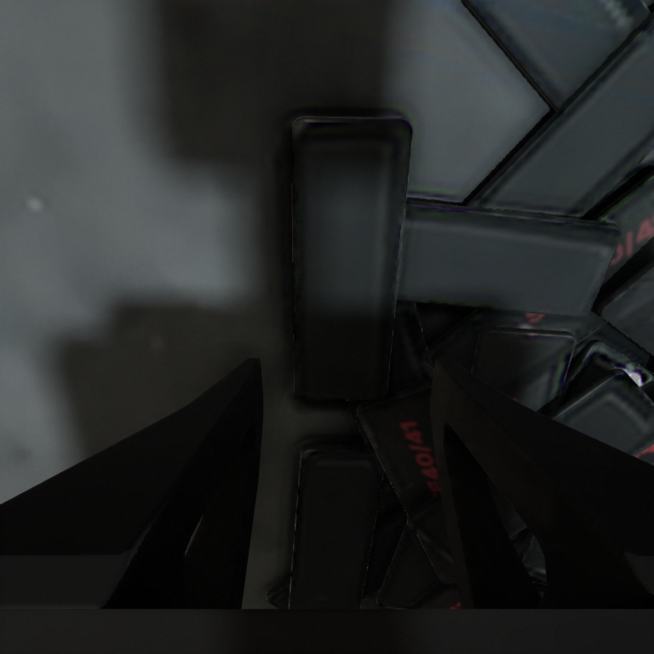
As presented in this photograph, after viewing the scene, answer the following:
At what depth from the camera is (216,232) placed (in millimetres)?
126

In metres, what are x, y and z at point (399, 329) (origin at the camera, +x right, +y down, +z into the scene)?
(0.018, 0.001, 0.138)

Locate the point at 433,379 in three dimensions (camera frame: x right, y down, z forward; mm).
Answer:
(23, 11, 124)

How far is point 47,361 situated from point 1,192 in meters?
0.041

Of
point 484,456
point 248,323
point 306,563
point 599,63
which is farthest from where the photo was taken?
point 306,563

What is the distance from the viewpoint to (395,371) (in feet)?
0.473

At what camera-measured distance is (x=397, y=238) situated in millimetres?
120

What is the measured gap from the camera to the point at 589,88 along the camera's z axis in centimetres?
11.3

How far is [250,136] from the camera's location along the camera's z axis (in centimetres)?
11.7

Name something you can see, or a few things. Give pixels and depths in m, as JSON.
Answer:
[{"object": "black label", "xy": [346, 351], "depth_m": 0.136}]

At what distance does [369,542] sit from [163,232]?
4.23 inches

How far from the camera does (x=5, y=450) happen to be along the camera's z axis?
149 millimetres

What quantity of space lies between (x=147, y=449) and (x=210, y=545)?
0.038 meters

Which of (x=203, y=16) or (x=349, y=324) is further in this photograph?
(x=349, y=324)

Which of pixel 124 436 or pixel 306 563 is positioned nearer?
pixel 124 436

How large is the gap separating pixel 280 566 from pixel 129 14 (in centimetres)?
15.3

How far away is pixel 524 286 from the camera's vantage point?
0.425ft

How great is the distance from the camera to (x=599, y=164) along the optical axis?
0.122 metres
